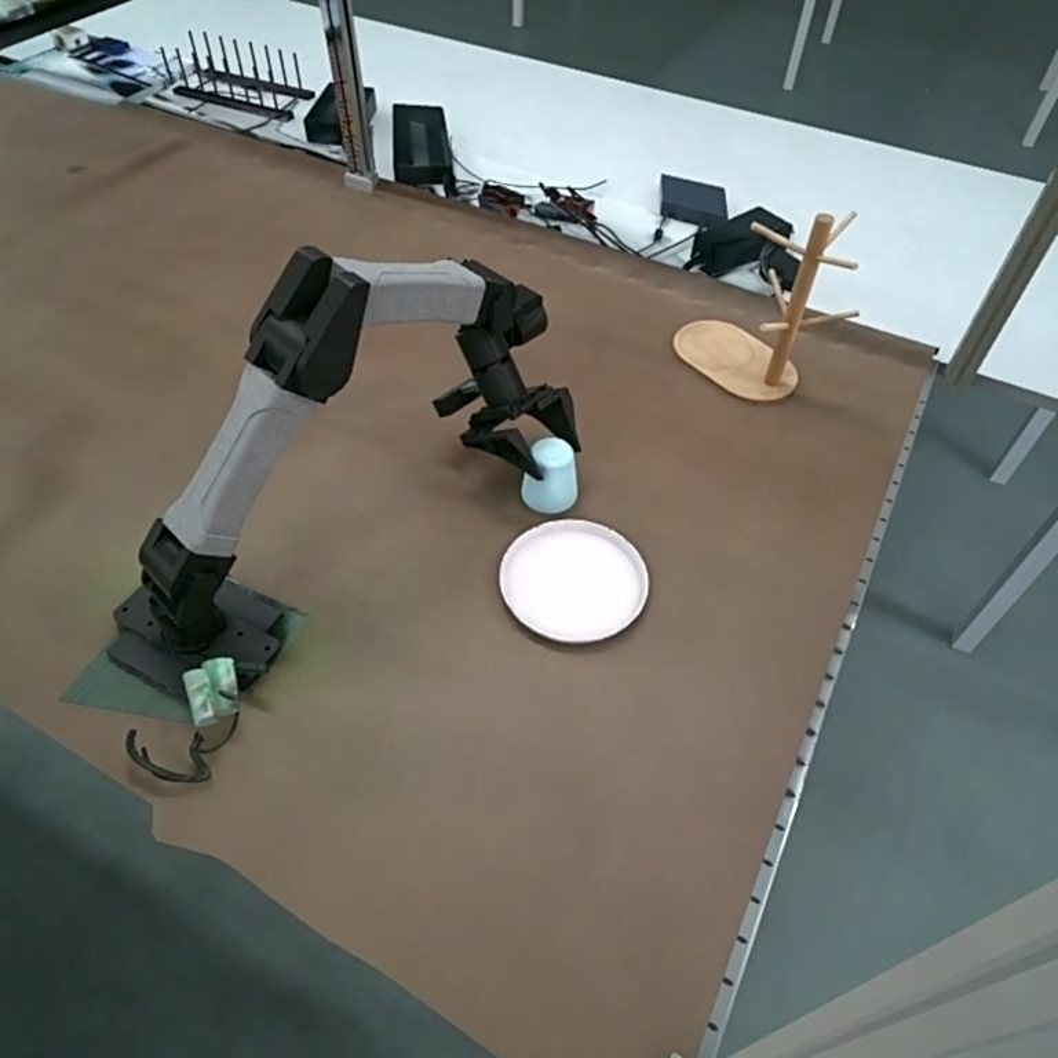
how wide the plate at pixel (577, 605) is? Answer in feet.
0.6 feet
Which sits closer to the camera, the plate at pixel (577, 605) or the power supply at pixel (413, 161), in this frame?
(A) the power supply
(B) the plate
(B)
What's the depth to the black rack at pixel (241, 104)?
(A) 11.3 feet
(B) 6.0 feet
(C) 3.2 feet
(B)
